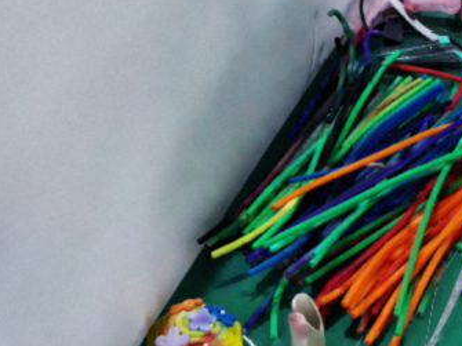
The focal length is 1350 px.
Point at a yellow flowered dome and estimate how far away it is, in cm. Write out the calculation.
Position in the image: (177, 334)
Edge pixels: (147, 337), (242, 337)
Apparent span = 242 − 147 = 95 px
Real span ≈ 8.0 cm
Distance = focal length × real span / apparent span = 1350 × 8.0 / 95 = 113.7 cm
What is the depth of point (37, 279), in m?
0.951
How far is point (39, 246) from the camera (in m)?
0.943
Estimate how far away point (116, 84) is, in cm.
100.3
